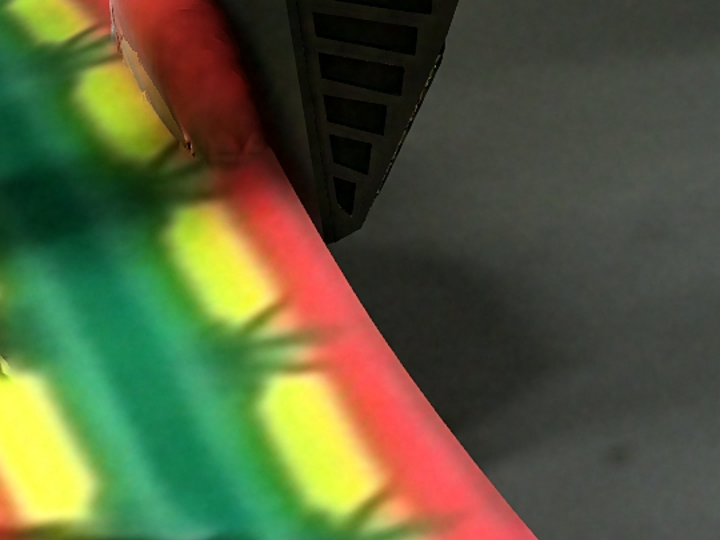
In this picture, how far from the camera is the surface at column 443, row 276 (centimetres)? Just the number.

43.0

In this picture, how far from the camera is the surface at column 182, row 176 (centimetres)? Just the number.

36.6

In this picture, how far from the camera is the surface at column 248, row 47 (centimetres)? Just the number.

36.9

